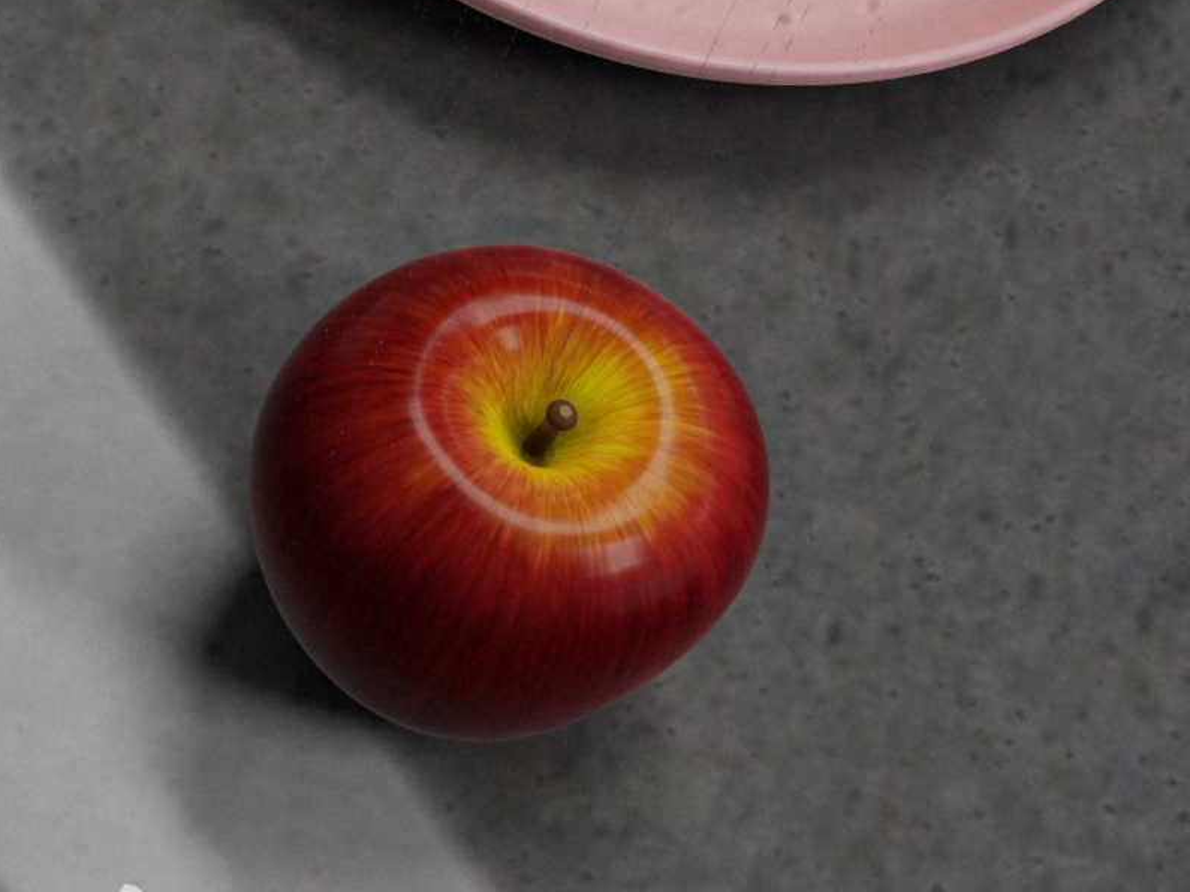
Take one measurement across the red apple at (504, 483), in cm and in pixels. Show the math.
Actual size ≈ 8.4 cm
Edges: (288, 628), (714, 344)
Size in the image = sqrt((714 - 288)^2 + (628 - 344)^2) = 512 px
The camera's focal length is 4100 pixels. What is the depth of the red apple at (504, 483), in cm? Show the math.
Depth = focal length * actual size / size in the image = 4100 * 8.4 / 512 = 67.3 cm
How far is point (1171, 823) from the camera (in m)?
0.73
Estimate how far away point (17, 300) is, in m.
0.73
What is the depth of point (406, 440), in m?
0.64
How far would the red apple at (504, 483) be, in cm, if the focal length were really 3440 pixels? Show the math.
Depth = focal length * actual size / size in the image = 3440 * 8.4 / 512 = 56.4 cm
